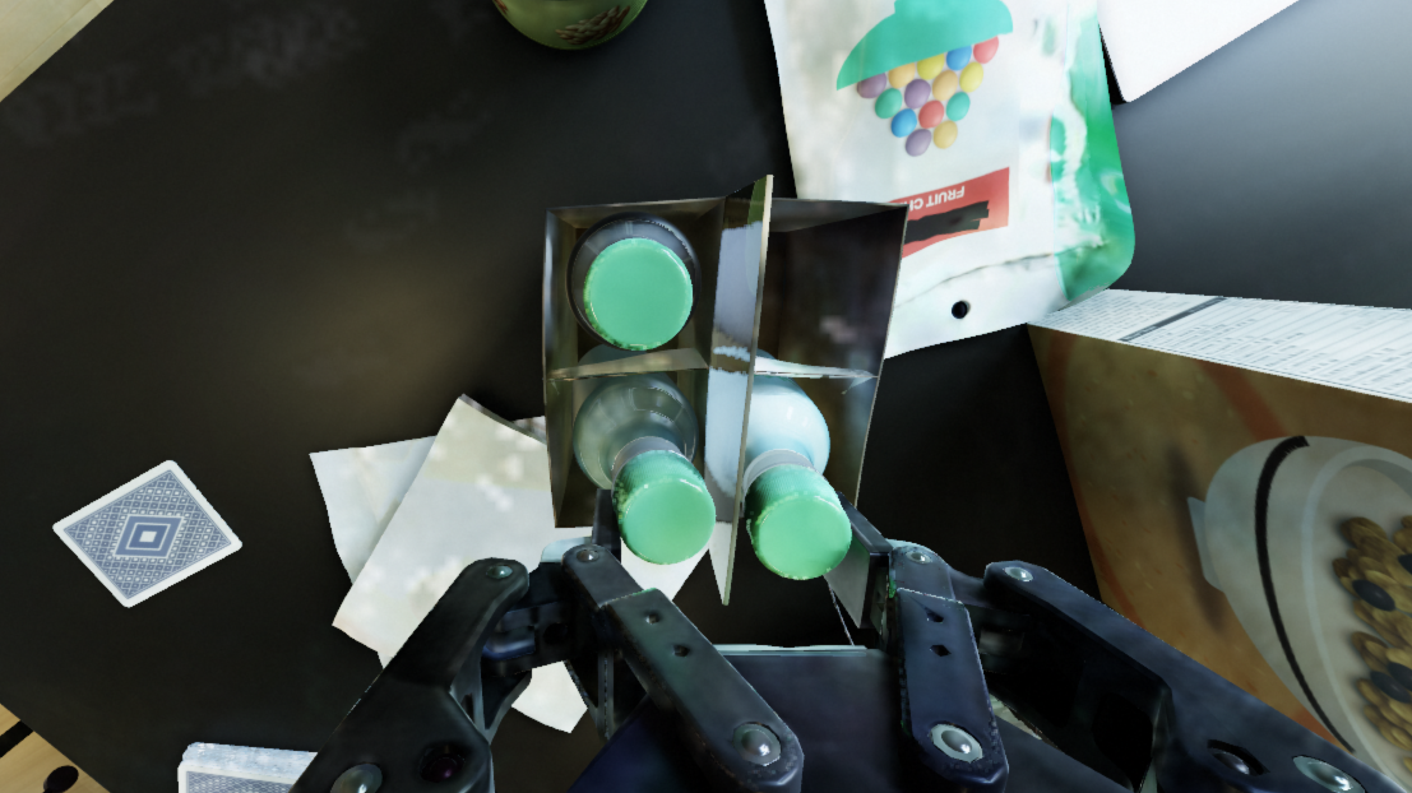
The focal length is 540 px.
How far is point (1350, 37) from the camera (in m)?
0.26
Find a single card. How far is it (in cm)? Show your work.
Location: (135, 531)
Edge pixels: (119, 487), (174, 583)
Size in pixels = sqrt((174 - 119)^2 + (583 - 487)^2) = 111 px
Physical size: about 6.5 cm
Depth = focal length * physical size / size in pixels = 540 * 6.5 / 111 = 31.6 cm
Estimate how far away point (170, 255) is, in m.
0.27
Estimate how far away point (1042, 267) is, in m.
0.27
